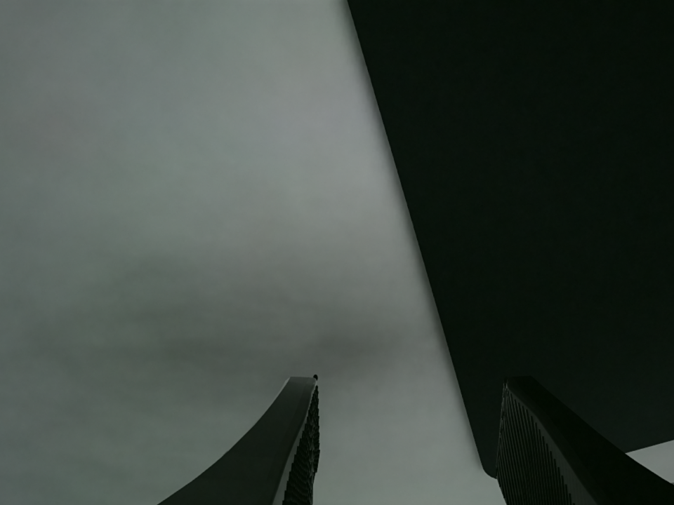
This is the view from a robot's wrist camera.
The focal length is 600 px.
**Question:** What's the depth to the spot at pixel column 166, row 412?
**Answer:** Roughly 0.174 meters.

**Question:** Does the spot at pixel column 388, row 133 lie farther from the camera than the spot at pixel column 660, row 258? Return a boolean.
**Answer:** False

**Question:** the depth at the spot at pixel column 504, row 29?
**Answer:** I'd say 0.106 meters.

**Question:** What's the z-distance of the spot at pixel column 512, row 364 from the camera?
**Answer:** 0.172 meters from the camera.

**Question:** How far into the scene is the spot at pixel column 441, row 125, counting from the camera?
**Answer:** The spot at pixel column 441, row 125 sits about 0.118 meters away.

**Question:** camera to the spot at pixel column 264, row 454 distance pls
**Answer:** It's roughly 0.097 meters from the lens.

